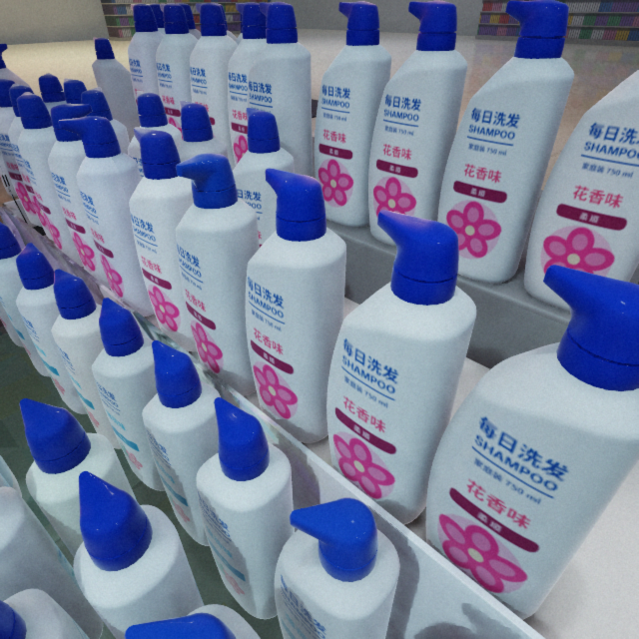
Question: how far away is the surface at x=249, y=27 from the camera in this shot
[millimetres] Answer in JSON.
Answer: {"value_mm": 565}

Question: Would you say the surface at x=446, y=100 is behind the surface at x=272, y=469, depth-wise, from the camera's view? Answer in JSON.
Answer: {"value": true}

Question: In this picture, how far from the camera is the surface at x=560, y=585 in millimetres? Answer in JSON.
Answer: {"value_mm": 313}

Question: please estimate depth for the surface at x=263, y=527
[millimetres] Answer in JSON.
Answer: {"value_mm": 326}

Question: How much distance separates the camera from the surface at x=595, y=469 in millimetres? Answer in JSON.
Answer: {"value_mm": 196}

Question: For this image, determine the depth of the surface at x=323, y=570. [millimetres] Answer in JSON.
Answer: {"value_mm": 262}

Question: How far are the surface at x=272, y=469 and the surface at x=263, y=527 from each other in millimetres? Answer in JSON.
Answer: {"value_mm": 46}

